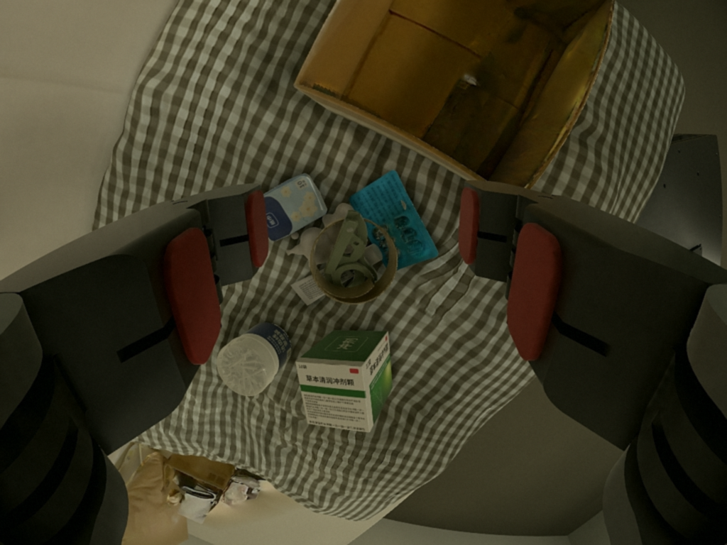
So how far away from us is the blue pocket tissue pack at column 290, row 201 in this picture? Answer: Maybe 31.1 centimetres.
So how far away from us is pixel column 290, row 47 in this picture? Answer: Maybe 25.1 centimetres.
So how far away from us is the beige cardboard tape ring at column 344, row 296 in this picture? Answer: Maybe 30.2 centimetres.
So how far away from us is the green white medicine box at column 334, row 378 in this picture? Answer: Maybe 27.3 centimetres.
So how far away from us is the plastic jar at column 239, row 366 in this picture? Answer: Maybe 30.7 centimetres.
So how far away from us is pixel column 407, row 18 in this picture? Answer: Maybe 23.9 centimetres.
